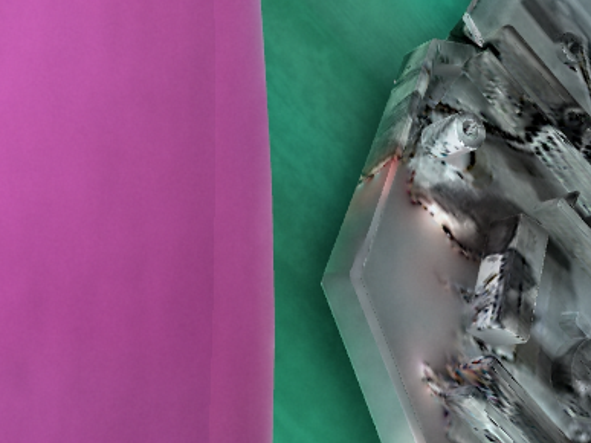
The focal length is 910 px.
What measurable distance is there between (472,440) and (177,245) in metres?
0.155

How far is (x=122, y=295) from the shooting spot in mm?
119

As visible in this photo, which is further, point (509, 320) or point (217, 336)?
point (509, 320)

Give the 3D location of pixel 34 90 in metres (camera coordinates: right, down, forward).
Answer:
(-0.036, -0.018, 0.123)

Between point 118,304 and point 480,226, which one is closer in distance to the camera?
point 118,304

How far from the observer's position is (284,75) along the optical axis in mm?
274

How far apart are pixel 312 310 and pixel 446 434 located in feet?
0.163

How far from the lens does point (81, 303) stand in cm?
11.5

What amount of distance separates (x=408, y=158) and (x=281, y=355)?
0.225ft

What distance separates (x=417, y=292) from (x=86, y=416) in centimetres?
15.9

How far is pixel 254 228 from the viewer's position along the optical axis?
0.148 m

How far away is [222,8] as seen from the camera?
15.3 cm

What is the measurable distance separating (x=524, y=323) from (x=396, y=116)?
0.223 feet

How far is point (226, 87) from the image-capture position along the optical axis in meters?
0.149

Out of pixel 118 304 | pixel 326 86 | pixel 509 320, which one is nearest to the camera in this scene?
pixel 118 304

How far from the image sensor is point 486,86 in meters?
0.283

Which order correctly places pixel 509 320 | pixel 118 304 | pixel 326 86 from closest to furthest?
1. pixel 118 304
2. pixel 509 320
3. pixel 326 86

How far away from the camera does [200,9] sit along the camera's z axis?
5.80 inches

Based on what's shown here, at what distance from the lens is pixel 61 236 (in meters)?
0.117

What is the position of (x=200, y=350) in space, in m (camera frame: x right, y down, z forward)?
(-0.013, 0.018, 0.127)

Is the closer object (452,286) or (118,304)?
(118,304)

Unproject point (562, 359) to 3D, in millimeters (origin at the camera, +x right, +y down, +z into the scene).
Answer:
(80, 41, 277)
